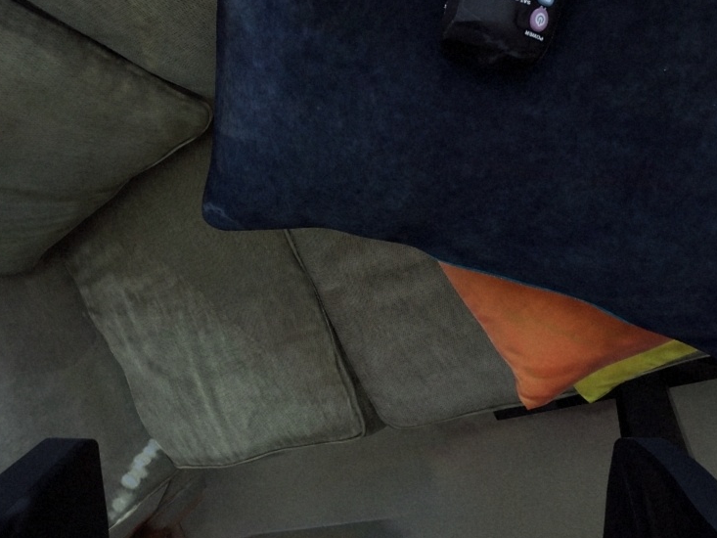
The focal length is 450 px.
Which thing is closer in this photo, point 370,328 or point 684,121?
point 684,121

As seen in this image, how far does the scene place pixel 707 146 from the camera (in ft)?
0.666

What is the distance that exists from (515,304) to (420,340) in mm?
278

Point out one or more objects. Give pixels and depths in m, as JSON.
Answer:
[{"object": "black remote", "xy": [494, 5], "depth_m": 0.174}]

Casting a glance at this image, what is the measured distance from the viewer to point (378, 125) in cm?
23.6

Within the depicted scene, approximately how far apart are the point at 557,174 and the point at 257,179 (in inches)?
7.53

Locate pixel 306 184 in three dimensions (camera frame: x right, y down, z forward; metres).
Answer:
(-0.034, -0.055, 0.288)

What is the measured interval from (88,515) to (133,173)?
2.449 ft

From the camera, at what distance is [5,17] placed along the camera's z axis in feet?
1.458

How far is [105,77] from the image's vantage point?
53.6 cm

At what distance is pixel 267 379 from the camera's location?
2.577ft

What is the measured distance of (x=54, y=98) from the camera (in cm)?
52.1

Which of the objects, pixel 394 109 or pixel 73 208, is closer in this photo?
pixel 394 109

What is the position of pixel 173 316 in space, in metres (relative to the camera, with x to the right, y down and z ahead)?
(-0.339, 0.084, 0.842)

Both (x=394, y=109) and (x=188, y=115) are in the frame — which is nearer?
(x=394, y=109)

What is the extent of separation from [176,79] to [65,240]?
0.558 metres

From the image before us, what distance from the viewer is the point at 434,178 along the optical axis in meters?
0.244

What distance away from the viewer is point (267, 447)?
0.855 metres
